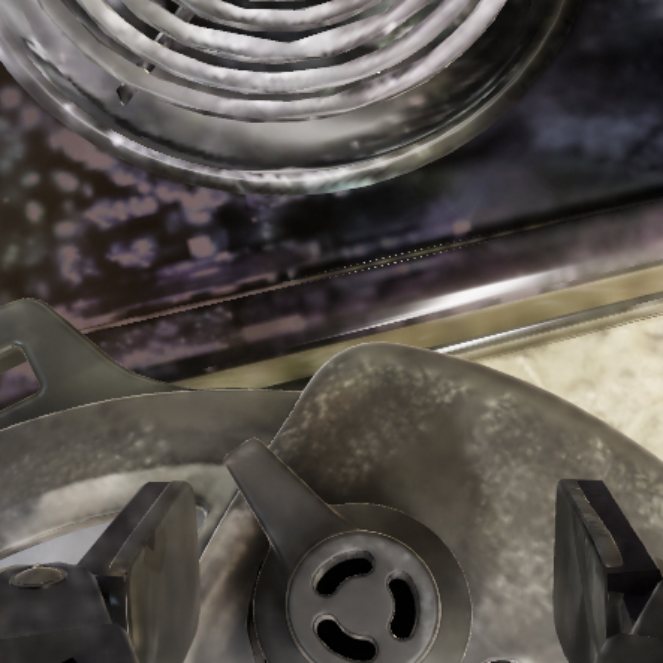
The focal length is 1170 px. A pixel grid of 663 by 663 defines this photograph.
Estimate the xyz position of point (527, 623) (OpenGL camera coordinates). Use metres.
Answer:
(0.030, -0.045, -0.179)

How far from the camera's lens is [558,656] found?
0.581 ft

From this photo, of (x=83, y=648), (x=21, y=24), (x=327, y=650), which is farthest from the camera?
(x=21, y=24)

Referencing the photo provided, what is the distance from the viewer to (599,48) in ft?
1.374

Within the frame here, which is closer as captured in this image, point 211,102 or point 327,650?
point 327,650

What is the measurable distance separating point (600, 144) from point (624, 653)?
0.337 m

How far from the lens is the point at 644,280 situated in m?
0.410

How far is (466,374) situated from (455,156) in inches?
8.62

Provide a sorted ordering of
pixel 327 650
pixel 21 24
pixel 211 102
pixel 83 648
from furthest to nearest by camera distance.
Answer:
pixel 21 24, pixel 211 102, pixel 327 650, pixel 83 648

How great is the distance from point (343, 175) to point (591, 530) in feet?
0.920

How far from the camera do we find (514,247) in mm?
392

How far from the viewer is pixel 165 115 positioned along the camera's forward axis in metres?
0.437

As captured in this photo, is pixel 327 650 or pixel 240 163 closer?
pixel 327 650

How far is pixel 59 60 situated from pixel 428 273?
6.28 inches

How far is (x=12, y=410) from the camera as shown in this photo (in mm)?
243

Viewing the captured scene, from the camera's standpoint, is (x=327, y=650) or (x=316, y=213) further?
(x=316, y=213)

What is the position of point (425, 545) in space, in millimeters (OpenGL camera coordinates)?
(13, -30, -162)

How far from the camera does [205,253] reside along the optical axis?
397 millimetres

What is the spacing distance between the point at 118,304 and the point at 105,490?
20.1 centimetres

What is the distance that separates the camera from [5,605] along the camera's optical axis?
0.370 feet

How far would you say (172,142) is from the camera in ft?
1.405

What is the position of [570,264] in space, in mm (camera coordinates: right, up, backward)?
(81, 23, -392)

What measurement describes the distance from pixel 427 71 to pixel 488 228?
58mm
